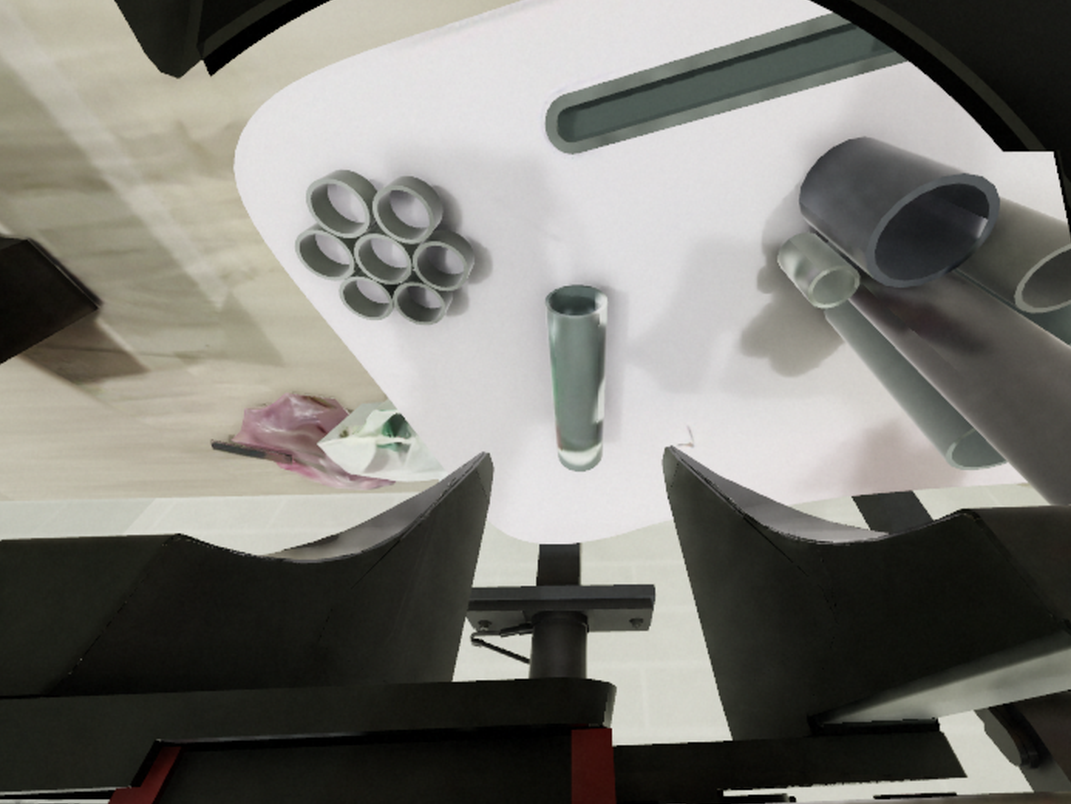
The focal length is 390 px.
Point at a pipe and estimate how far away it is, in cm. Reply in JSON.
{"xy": [584, 323], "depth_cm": 19.1}
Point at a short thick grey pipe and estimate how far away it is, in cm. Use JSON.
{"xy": [911, 221], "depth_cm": 16.4}
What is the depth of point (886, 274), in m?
0.150
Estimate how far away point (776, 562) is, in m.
0.070
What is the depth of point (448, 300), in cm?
21.1
